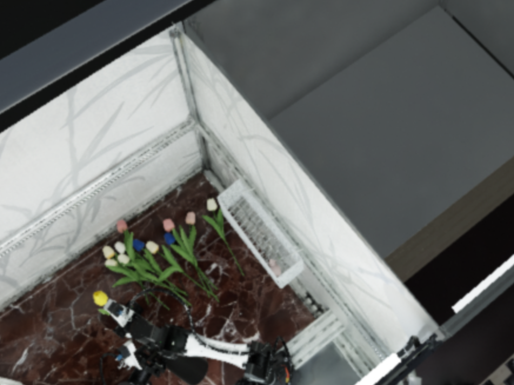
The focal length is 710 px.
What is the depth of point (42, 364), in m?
2.421
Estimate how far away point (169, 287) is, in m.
2.521
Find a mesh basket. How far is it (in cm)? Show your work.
Pixel: (289, 273)
Edge pixels: (228, 187), (296, 275)
Size in pixels = √((296 − 228)² + (275 − 187)²) = 111 px
True size ≈ 36.2 cm
Depth = focal length × true size ÷ size in pixels = 710 × 36.2 ÷ 111 = 231.5 cm
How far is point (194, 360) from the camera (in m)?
2.319
